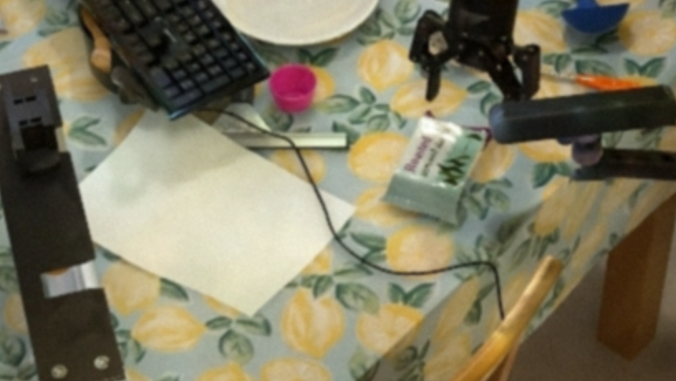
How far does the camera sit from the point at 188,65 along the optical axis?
7.198 ft

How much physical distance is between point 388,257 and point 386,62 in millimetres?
311

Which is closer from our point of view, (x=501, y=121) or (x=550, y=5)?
(x=501, y=121)

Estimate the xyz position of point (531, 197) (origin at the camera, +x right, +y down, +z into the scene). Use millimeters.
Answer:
(223, 8, 2185)

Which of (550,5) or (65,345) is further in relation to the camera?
(550,5)

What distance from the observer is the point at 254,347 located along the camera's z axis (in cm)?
205.3

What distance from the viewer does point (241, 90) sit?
2186mm

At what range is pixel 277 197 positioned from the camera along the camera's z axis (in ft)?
7.168

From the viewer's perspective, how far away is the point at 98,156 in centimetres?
224.0

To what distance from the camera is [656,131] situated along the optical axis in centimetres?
235.3

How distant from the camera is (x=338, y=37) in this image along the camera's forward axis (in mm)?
2365

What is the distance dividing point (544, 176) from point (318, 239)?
0.915ft

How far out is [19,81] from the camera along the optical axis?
6.403 ft

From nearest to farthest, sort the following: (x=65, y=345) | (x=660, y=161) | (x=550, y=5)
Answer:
(x=65, y=345)
(x=660, y=161)
(x=550, y=5)

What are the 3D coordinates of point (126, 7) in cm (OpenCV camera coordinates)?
(-25.7, -22.3, 226.2)

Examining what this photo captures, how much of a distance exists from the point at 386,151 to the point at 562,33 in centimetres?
29.6

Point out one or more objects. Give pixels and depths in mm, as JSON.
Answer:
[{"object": "white paper sheet", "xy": [138, 196], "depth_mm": 2180}, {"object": "black keyboard", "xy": [154, 15], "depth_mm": 2249}, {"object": "seaweed snack pack", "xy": [444, 171], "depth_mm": 2162}]

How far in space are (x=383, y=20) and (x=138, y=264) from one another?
0.489 m
